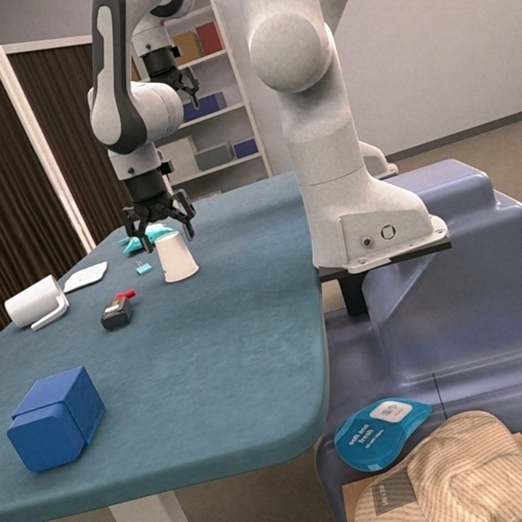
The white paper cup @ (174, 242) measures 61mm across.
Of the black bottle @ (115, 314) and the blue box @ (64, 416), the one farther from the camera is the black bottle.
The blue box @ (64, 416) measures 114mm across.
